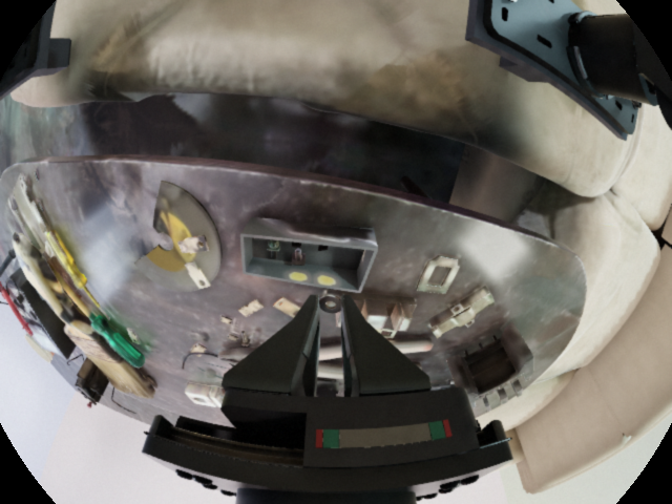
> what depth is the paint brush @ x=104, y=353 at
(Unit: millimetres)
approximately 230 millimetres
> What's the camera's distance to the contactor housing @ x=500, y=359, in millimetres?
approximately 234 millimetres
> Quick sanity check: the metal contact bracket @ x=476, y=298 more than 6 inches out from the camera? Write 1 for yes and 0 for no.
1
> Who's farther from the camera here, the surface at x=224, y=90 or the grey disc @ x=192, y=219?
the surface at x=224, y=90
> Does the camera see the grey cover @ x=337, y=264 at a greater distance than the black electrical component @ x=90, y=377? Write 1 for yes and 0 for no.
0
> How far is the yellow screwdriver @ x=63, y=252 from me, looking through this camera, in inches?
approximately 6.5 inches
